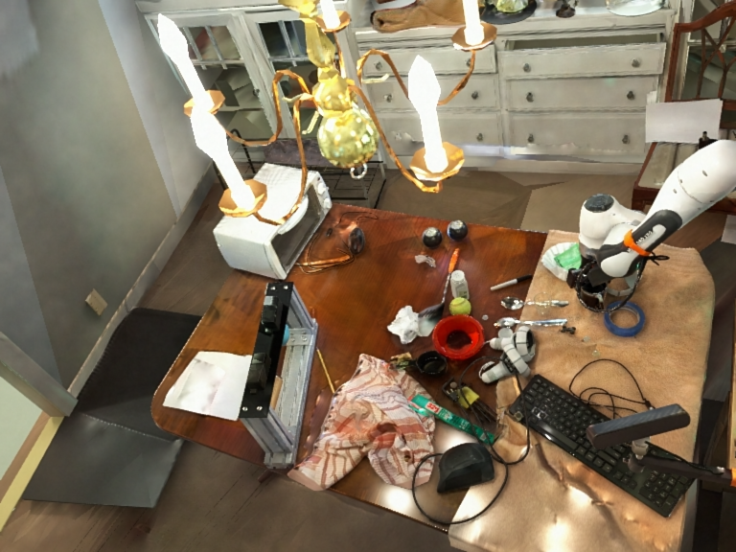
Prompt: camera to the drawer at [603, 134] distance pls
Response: 3.11 metres

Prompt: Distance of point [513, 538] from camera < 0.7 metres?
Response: nope

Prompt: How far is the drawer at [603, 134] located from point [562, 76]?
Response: 0.43 metres

